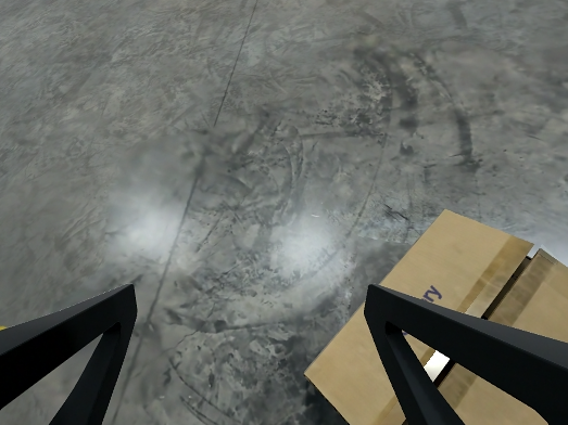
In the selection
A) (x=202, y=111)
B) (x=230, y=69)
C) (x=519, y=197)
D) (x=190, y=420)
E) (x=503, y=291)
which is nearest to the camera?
(x=503, y=291)

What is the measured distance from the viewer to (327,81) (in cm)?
112.3

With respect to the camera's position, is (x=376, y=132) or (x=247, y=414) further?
(x=376, y=132)

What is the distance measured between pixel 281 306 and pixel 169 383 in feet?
1.142

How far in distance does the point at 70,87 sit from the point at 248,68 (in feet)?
3.243

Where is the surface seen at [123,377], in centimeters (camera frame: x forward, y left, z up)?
(67.7, 43.4, -44.2)

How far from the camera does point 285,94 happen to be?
3.648 feet

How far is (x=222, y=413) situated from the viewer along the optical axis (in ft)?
2.102

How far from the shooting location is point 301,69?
1170 mm

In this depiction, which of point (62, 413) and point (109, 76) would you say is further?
point (109, 76)

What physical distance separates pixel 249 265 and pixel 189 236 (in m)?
0.222

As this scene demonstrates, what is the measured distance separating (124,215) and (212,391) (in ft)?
2.091

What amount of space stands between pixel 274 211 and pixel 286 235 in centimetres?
8.9

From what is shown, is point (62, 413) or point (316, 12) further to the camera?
point (316, 12)

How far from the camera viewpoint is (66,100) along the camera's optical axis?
124.8 centimetres

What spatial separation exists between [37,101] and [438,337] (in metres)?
1.929

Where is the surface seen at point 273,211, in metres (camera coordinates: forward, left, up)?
(0.876, 0.046, 0.004)

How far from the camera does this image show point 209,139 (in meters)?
1.039

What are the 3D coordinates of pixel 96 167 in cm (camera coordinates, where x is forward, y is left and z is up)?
(102.2, 78.5, 19.0)

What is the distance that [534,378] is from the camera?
0.057 metres

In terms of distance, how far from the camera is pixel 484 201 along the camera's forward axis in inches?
33.56

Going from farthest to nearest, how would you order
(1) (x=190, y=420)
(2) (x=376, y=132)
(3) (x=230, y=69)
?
(3) (x=230, y=69)
(2) (x=376, y=132)
(1) (x=190, y=420)

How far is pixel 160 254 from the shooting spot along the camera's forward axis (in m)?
0.832
